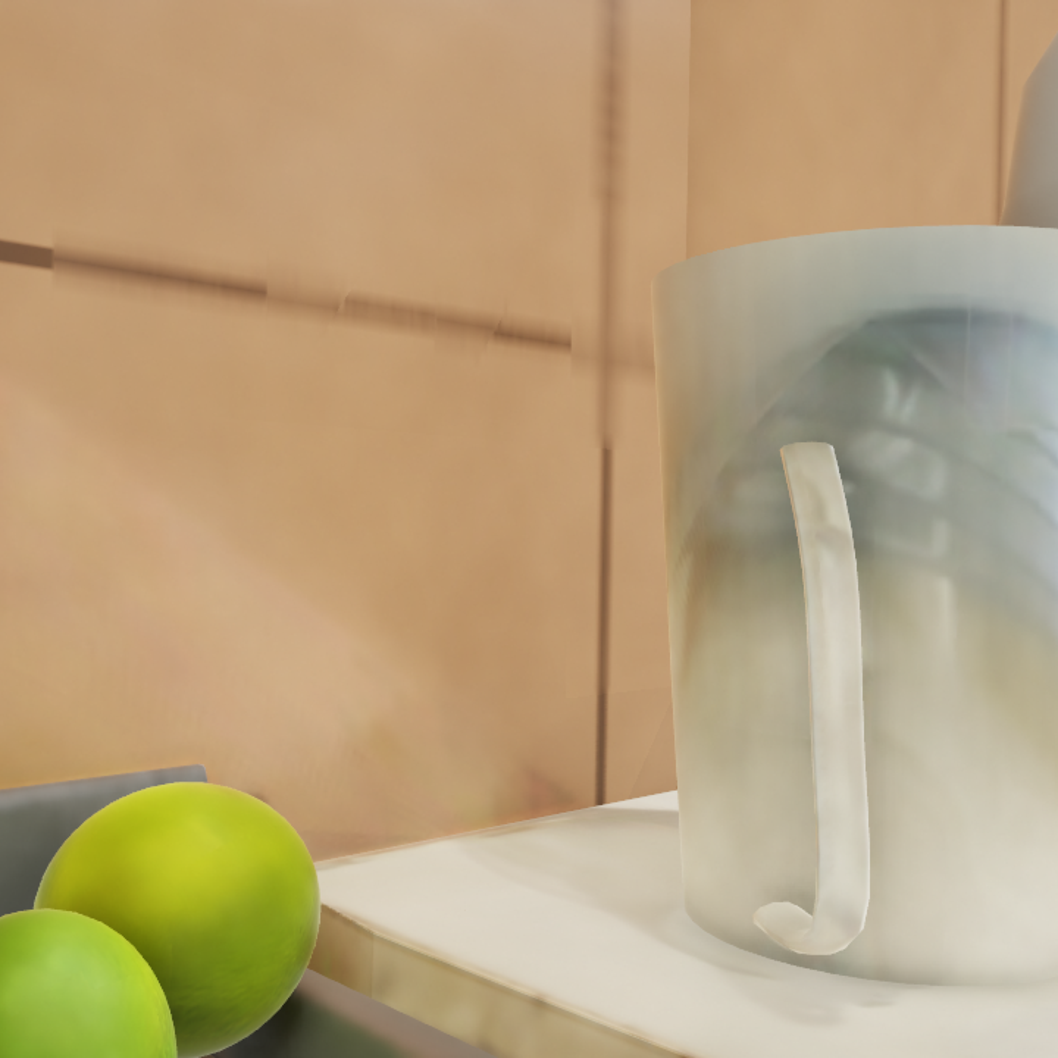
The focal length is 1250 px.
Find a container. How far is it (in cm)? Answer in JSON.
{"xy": [894, 839], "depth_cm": 29.6}
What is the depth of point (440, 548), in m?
0.433
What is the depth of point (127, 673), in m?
0.355
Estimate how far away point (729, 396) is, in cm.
31.3
